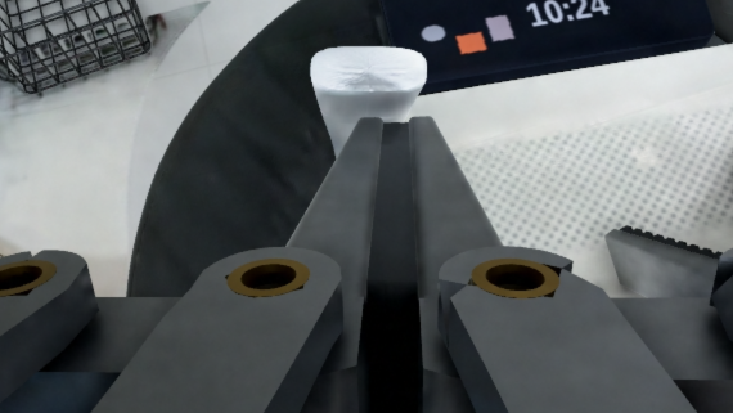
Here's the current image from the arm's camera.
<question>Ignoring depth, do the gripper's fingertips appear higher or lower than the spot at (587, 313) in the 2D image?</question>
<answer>higher</answer>
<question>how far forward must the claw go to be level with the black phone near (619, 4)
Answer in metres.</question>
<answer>0.204</answer>
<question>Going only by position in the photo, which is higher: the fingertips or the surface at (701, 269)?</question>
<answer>the fingertips</answer>
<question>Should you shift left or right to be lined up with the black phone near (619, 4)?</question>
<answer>right</answer>
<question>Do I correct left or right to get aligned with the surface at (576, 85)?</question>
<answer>right</answer>
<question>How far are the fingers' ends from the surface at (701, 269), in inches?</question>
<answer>4.1</answer>
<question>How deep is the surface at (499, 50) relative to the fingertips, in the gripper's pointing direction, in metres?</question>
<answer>0.185</answer>
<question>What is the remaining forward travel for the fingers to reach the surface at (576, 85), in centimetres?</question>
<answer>14.8</answer>
